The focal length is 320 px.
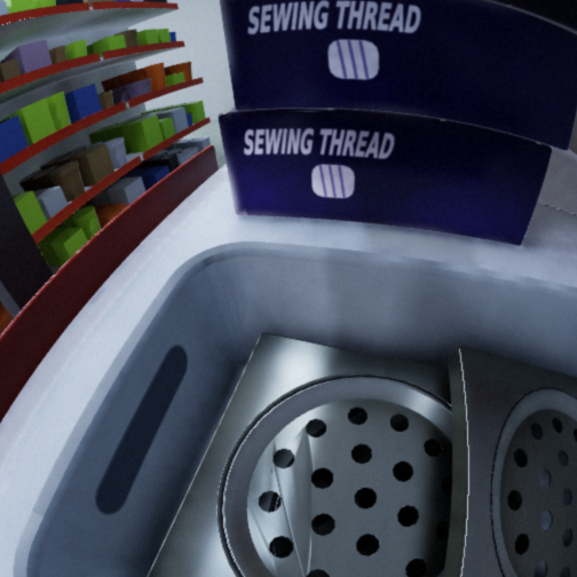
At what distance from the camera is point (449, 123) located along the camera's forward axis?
5.74 inches

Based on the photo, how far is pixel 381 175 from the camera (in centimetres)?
17.8

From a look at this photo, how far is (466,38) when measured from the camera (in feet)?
0.359

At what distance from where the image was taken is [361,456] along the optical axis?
9.4 centimetres

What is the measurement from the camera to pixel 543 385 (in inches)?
3.28

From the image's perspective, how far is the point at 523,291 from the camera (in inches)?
3.23

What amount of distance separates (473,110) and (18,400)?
0.937ft

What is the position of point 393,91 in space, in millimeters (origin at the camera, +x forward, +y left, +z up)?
(141, -57, 106)

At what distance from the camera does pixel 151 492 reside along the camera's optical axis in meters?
0.070

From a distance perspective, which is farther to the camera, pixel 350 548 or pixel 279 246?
pixel 279 246

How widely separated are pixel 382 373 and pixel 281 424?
3.8 cm

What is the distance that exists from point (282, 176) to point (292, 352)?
126 mm

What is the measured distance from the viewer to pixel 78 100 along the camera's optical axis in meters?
1.061

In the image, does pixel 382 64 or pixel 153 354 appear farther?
pixel 382 64

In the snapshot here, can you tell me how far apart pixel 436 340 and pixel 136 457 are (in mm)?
101

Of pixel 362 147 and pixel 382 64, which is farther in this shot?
pixel 362 147

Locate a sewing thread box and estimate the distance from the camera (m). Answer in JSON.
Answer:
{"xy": [269, 149], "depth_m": 0.182}

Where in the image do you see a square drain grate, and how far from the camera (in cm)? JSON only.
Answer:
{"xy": [475, 574], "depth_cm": 4.2}

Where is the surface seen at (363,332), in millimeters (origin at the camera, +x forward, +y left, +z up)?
(107, -26, -15)
